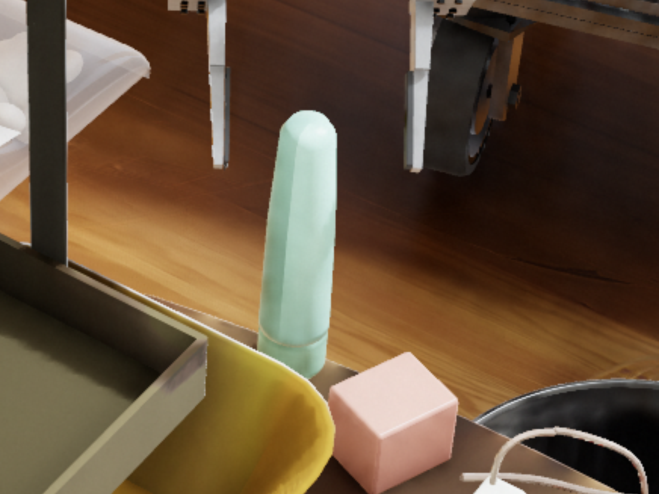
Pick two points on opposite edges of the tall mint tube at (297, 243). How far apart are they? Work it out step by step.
True size ≈ 3.3 cm
Edges: (266, 241), (333, 246)
Size in pixels = √((333 - 266)² + (246 - 241)²) = 67 px
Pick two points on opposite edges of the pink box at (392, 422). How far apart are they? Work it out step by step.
True size ≈ 5.6 cm
Edges: (367, 370), (417, 474)
Size in pixels = √((417 - 367)² + (474 - 370)²) = 115 px
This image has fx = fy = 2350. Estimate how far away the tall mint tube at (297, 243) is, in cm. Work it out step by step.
Depth = focal length · true size / size in pixels = 2350 · 3.3 / 67 = 115.7 cm
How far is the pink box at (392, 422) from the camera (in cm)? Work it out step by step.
Depth = focal length · true size / size in pixels = 2350 · 5.6 / 115 = 114.4 cm
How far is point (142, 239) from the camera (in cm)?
196.2
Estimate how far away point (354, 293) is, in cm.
191.1
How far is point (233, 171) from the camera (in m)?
2.027
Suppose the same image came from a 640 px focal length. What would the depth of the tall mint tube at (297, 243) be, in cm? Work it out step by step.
Depth = focal length · true size / size in pixels = 640 · 3.3 / 67 = 31.5 cm
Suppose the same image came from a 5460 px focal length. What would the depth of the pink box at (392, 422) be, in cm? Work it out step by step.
Depth = focal length · true size / size in pixels = 5460 · 5.6 / 115 = 265.9 cm
